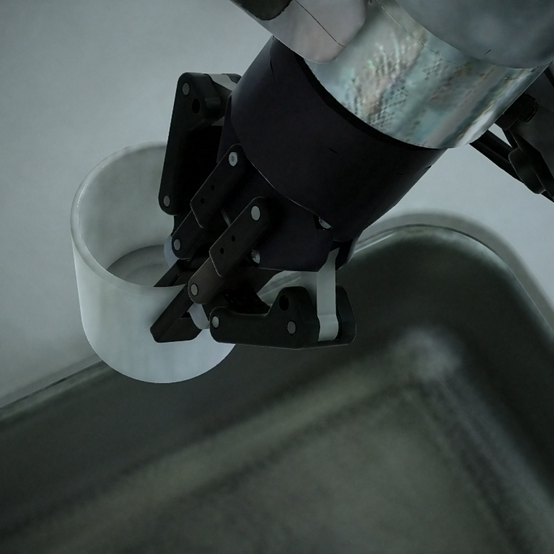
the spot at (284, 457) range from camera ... 979 millimetres.
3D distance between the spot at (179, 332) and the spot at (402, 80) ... 202 millimetres.
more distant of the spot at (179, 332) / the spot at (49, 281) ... The spot at (49, 281).
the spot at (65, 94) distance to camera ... 925 millimetres.
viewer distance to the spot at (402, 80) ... 572 millimetres.
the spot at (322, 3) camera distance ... 571 millimetres.
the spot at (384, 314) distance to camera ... 976 millimetres.
